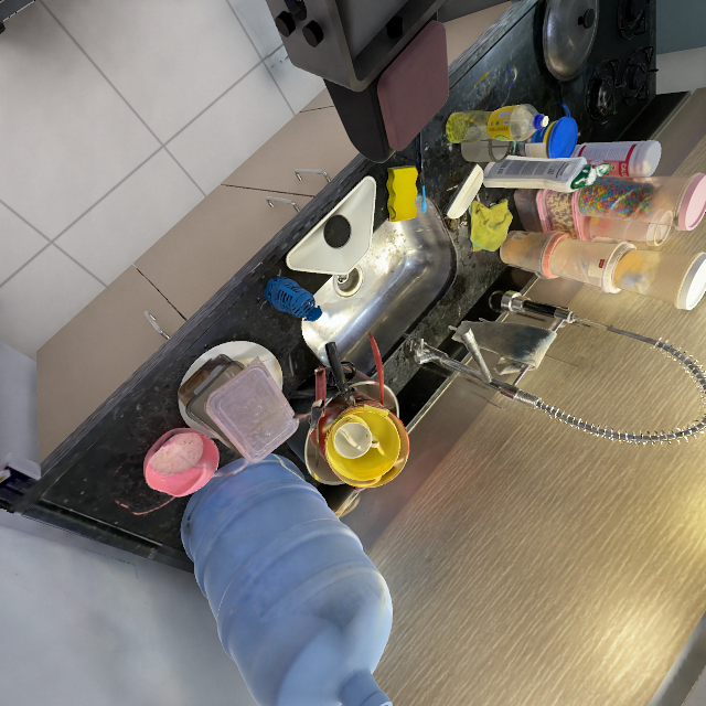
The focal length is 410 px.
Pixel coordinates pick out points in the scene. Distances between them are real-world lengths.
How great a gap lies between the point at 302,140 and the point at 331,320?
583mm

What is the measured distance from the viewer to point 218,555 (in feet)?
2.380

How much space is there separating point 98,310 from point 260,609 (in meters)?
1.010

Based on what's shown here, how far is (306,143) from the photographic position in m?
1.226

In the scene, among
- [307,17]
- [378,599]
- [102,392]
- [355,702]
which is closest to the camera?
[307,17]

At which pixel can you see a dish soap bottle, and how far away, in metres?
[477,129], 0.859 metres

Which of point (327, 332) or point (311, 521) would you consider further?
point (327, 332)

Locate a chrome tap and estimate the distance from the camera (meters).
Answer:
[512, 388], 0.906 meters

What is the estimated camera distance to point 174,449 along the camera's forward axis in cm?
79.3

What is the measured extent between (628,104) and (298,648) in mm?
1662

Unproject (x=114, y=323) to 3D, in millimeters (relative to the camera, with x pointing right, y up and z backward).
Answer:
(-634, 78, -1094)

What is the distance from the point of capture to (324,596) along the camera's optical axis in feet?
2.028

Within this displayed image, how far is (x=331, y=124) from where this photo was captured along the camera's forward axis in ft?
4.008

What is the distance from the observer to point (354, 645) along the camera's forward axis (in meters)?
0.614

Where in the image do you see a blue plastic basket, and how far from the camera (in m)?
(292,300), 0.731 m

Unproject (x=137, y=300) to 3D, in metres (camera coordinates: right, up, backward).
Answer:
(-0.584, 0.142, -1.115)

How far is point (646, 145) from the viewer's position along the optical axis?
0.951m

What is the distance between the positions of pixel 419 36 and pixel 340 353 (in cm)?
107.8

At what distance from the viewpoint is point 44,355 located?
1.223m

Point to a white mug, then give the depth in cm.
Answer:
(354, 441), 92.7 cm

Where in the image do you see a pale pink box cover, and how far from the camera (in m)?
[263,421], 0.787 m

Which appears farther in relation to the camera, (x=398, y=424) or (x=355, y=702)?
(x=398, y=424)

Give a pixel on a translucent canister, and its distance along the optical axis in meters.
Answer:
(579,267), 1.015 meters
